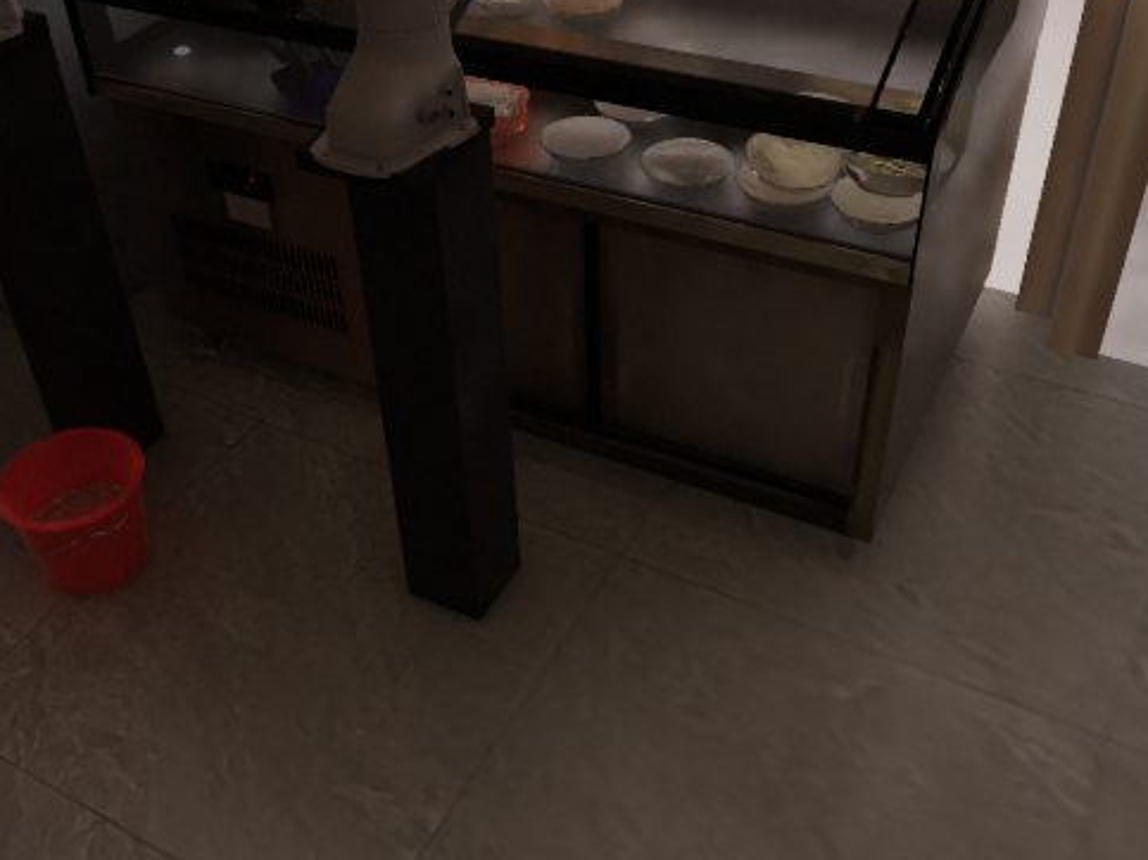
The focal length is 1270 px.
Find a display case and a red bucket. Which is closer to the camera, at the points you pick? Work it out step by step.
Display case: pixel (944, 234), depth ≈ 189.5 cm
Red bucket: pixel (89, 476), depth ≈ 225.5 cm
Comparison: 189.5 < 225.5
Answer: display case
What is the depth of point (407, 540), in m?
2.055
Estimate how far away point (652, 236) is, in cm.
192.2
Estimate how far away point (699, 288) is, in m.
1.995
